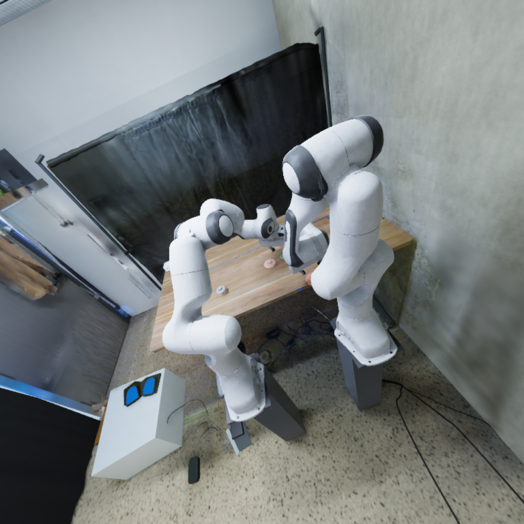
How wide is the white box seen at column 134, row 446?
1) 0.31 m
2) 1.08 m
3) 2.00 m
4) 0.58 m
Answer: 4
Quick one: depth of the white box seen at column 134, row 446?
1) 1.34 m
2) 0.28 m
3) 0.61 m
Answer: 1
